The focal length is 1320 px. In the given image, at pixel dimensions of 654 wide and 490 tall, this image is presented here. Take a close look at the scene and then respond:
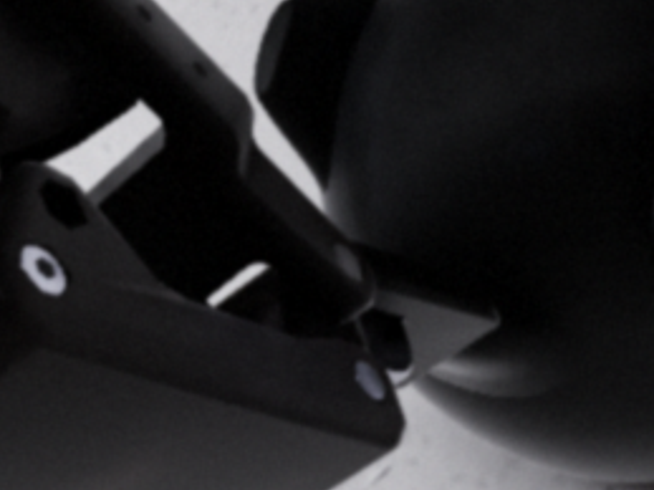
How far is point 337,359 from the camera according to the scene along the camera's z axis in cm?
14.7

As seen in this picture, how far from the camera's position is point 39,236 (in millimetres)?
118

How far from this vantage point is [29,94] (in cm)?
13.6

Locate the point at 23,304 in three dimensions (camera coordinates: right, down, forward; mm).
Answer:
(-26, 5, 111)

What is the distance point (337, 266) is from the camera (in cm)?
16.0

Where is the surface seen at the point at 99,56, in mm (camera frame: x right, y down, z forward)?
(-26, -21, 147)

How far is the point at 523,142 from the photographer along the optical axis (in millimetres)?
209

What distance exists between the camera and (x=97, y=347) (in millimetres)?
115

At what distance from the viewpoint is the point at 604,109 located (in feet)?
0.668

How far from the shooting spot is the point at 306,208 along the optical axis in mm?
163

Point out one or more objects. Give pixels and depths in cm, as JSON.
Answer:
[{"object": "black bowl", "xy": [650, 173], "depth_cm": 20.2}]

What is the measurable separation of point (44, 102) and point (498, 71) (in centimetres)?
9.5
